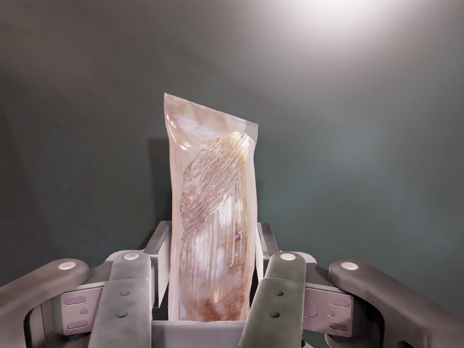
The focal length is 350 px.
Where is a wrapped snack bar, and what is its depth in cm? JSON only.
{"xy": [225, 154], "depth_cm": 14.0}
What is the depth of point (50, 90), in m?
0.171
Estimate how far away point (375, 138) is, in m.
0.179
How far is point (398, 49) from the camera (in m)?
0.171
